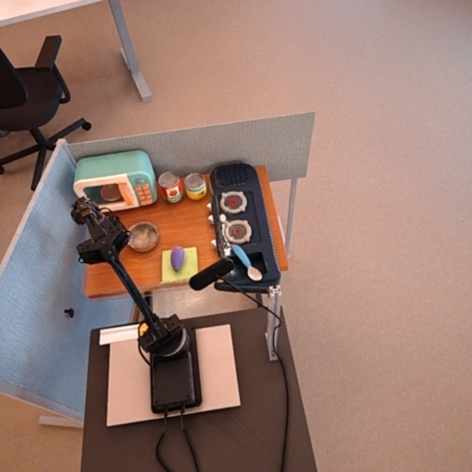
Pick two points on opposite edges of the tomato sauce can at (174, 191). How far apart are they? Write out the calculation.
Physical size ≈ 6.5 cm
Opposite edges: (162, 195), (182, 190)
Size in the image = √((182 - 162)² + (195 - 190)²) = 21 px
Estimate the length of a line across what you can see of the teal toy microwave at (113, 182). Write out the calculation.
Physical size ≈ 24.4 cm
Opposite edges: (73, 188), (154, 176)
Size in the image = √((154 - 73)² + (188 - 176)²) = 82 px
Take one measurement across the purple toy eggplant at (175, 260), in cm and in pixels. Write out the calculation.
Physical size ≈ 6.8 cm
Opposite edges: (173, 269), (179, 247)
Size in the image = √((179 - 173)² + (269 - 247)²) = 23 px
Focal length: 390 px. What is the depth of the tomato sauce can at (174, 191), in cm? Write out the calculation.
Distance from the camera = focal length × physical size / size in the image = 390 × 6.5 / 21 = 120.7 cm
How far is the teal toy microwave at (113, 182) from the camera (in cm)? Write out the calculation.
Distance from the camera = focal length × physical size / size in the image = 390 × 24.4 / 82 = 116.0 cm
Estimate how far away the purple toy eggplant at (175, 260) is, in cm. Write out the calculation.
Distance from the camera = focal length × physical size / size in the image = 390 × 6.8 / 23 = 115.3 cm
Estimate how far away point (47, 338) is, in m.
1.154
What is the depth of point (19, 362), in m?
1.030
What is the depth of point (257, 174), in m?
1.278
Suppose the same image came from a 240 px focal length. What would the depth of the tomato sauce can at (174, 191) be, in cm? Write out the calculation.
Distance from the camera = focal length × physical size / size in the image = 240 × 6.5 / 21 = 74.3 cm
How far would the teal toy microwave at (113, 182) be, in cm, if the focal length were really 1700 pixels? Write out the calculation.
Distance from the camera = focal length × physical size / size in the image = 1700 × 24.4 / 82 = 505.9 cm
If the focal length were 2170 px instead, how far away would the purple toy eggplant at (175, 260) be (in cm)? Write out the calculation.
Distance from the camera = focal length × physical size / size in the image = 2170 × 6.8 / 23 = 641.6 cm
